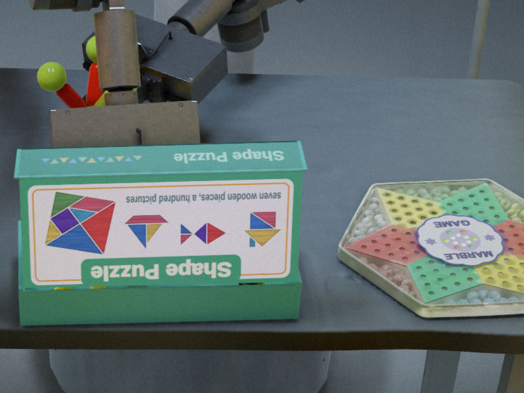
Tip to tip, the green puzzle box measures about 1.0 feet.
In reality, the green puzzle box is 0.7 feet wide.
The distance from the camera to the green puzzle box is 5.4 feet.
